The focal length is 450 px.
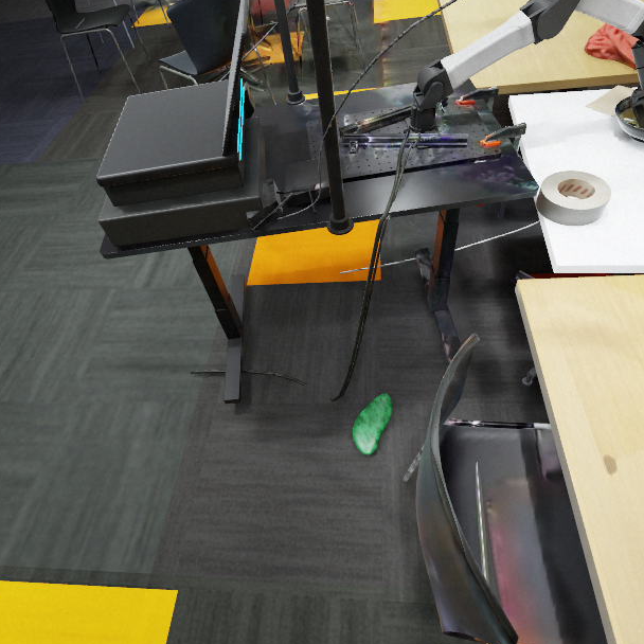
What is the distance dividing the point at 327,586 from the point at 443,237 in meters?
1.101

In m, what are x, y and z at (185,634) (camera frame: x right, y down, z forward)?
(-0.376, 0.865, 1.234)

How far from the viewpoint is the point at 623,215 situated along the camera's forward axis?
1030mm

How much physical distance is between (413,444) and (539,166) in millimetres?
912

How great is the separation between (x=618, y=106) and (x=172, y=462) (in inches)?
68.05

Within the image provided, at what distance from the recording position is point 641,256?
0.946 metres

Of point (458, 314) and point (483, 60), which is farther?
point (458, 314)

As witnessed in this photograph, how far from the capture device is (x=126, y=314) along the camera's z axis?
6.703 feet

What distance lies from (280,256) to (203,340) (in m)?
0.557

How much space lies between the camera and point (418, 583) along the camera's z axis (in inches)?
48.98

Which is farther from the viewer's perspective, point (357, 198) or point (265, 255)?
point (265, 255)

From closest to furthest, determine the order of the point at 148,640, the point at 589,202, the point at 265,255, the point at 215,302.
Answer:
the point at 589,202 → the point at 148,640 → the point at 215,302 → the point at 265,255

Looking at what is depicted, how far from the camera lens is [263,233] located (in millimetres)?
1032

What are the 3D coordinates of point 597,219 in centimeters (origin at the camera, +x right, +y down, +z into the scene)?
(62.8, -23.3, 102.7)

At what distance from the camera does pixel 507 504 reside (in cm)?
92.9

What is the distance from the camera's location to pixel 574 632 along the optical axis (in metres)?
0.775

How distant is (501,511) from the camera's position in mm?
924
